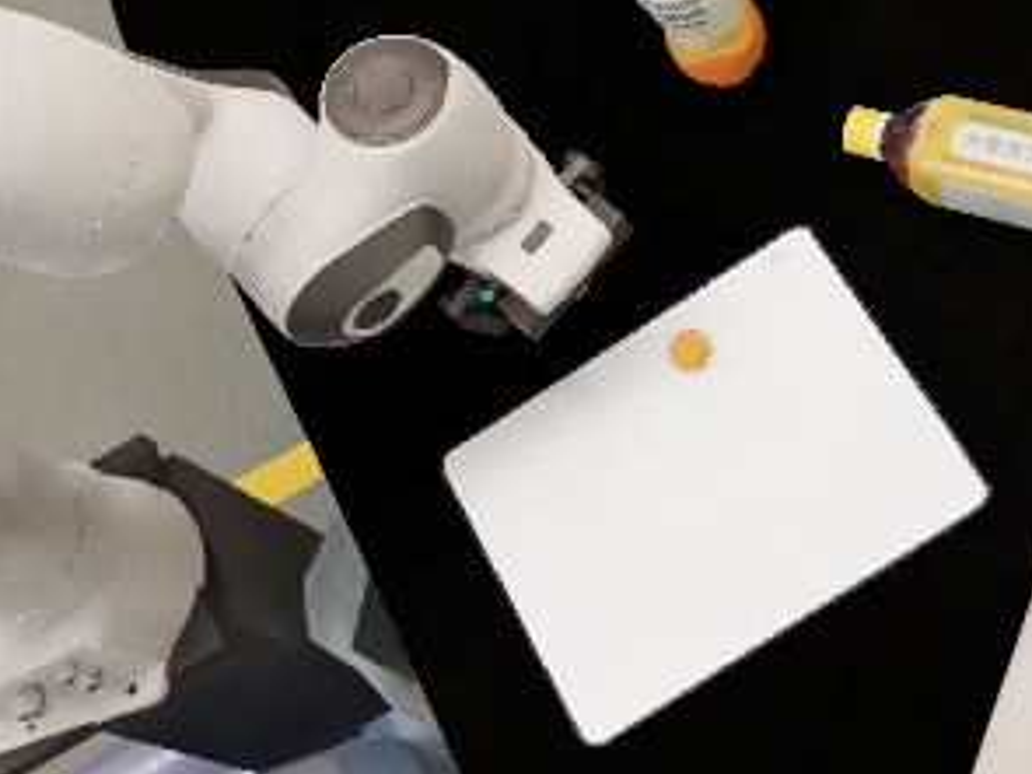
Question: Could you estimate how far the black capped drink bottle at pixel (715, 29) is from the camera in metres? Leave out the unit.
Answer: 1.34

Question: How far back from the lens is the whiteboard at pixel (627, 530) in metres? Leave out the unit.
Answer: 1.32

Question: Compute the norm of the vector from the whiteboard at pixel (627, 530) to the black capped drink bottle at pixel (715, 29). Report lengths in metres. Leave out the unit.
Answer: 0.33

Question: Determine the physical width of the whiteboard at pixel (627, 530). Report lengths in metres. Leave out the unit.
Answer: 0.30

